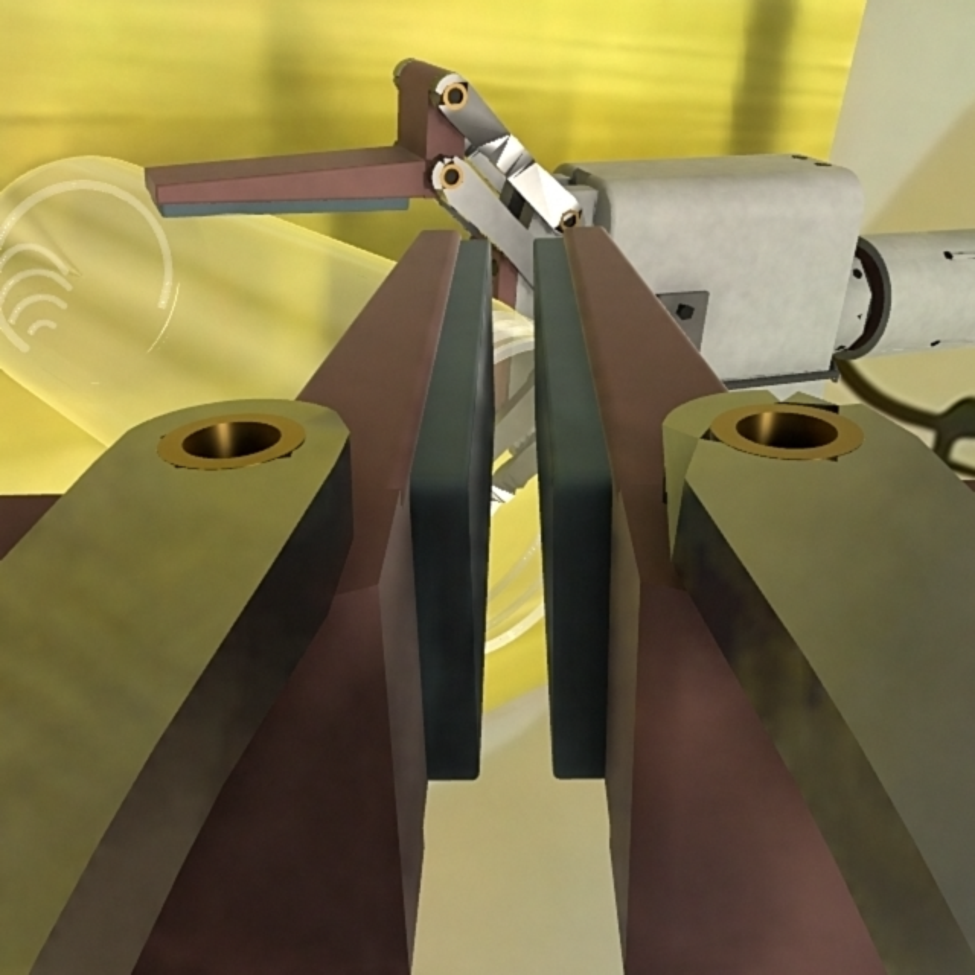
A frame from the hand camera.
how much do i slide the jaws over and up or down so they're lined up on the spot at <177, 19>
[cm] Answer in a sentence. To aim the arm at the spot at <177, 19>, jog it 9.7 cm left and 2.5 cm up.
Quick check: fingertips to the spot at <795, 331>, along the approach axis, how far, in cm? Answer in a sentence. In the gripper's forward direction, the gap from the tips to the spot at <795, 331> measures 20.0 cm.
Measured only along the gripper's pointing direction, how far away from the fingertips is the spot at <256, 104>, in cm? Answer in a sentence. The remaining forward travel before the fingers are even with the spot at <256, 104> is 24.4 cm.
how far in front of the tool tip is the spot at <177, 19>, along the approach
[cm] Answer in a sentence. The approach-axis offset between the TCP and the spot at <177, 19> is 22.6 cm.
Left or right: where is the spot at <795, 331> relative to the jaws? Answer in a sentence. Relative to the gripper, the spot at <795, 331> is on the right.
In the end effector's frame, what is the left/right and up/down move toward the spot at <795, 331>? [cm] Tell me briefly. You'd move 8.4 cm right and 5.8 cm down.
